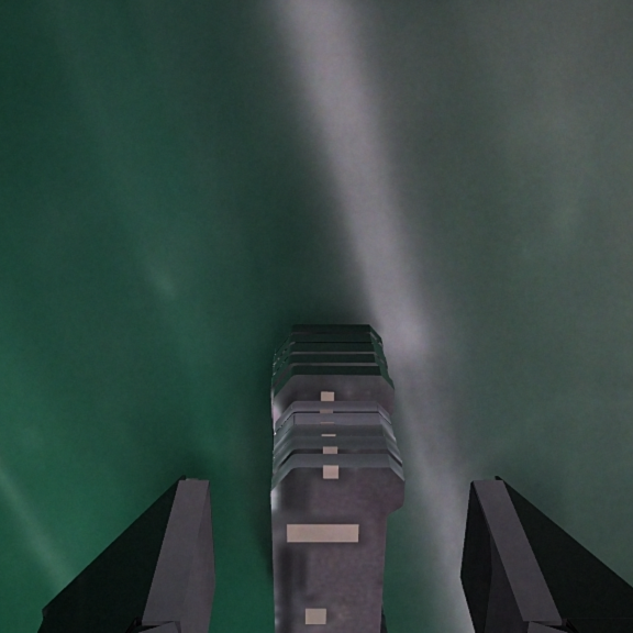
how to center the jaws on the spot at pixel [361, 330]? left or right, up or down, how much
(in meters) Reply in plain English.
0.004m to the right and 0.041m up to line up with the spot at pixel [361, 330].
how much to move the arm left or right and up or down so it lines up with the spot at pixel [357, 340]
(in meters) Answer in a sentence.
Move the gripper 0.003m to the right and 0.041m up.
What move in the plane normal to the approach direction makes the tool tip face the spot at pixel [353, 328] head-on? (in meters) Answer in a sentence.
Slide 0.003m to the right and 0.041m up.
Along the gripper's forward direction, how far do the fingertips have left to the spot at pixel [353, 328]? (in meters) Tell me briefly.
Roughly 0.011m.
Determine the axial distance between the fingertips and the spot at pixel [357, 340]. (in meters) Tell me briefly.
Approximately 0.005m.
